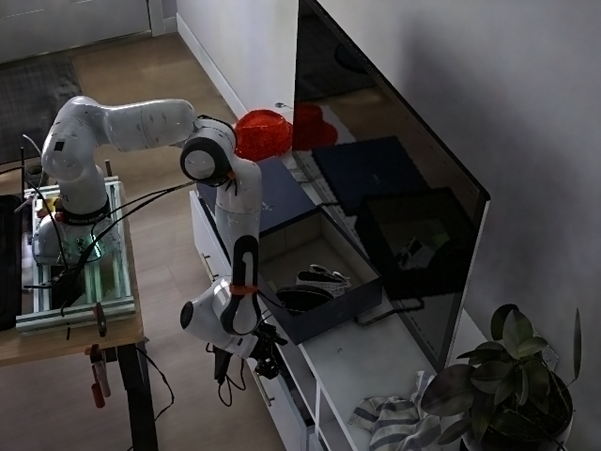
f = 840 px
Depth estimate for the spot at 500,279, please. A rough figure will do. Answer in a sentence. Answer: I'd estimate 2.2 m.
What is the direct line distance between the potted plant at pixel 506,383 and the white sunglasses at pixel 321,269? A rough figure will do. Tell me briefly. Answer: Roughly 0.8 m in a straight line.
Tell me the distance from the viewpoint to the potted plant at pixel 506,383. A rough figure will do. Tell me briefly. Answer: Estimated at 1.6 m.
